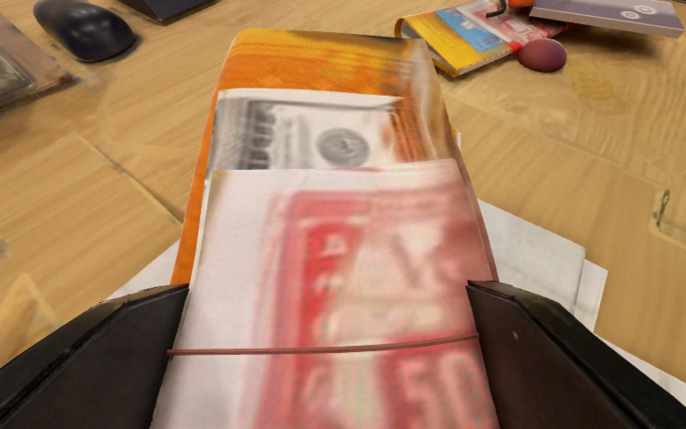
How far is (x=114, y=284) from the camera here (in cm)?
13.6

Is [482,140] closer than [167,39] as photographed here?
Yes

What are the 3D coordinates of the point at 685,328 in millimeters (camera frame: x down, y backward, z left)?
(52, -123, -157)

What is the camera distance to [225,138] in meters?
0.083

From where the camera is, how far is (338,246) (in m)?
0.071

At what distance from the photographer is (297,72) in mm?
101

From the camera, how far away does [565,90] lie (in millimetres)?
216

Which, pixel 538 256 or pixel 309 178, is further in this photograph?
pixel 538 256

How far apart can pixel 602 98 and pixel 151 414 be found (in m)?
0.315

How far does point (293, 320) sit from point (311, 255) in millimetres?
16

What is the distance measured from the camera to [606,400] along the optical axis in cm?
3.1

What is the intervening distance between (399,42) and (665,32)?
26.6cm

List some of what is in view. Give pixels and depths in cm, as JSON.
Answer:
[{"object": "reddish-purple ovoid", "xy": [538, 53], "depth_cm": 22.4}]

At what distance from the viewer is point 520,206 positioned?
0.158 m

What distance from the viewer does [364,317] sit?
6.2cm

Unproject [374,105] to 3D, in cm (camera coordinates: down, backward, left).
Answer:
(-4.0, -9.8, -1.2)

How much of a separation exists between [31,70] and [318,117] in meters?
0.304

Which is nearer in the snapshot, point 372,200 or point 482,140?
point 372,200
